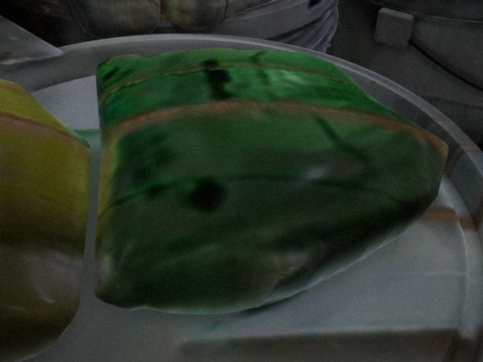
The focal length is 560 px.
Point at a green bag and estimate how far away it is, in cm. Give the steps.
Pixel: (228, 134)
Opposite edges: (99, 179), (440, 184)
Span in the image = sqrt((440 - 99)^2 + (184 - 179)^2) = 341 px
True span: about 12.1 cm
Distance from the camera = focal length * true span / span in the image = 560 * 12.1 / 341 = 19.9 cm
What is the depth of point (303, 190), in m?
0.183
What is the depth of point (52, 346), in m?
0.192
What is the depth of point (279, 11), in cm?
38.7
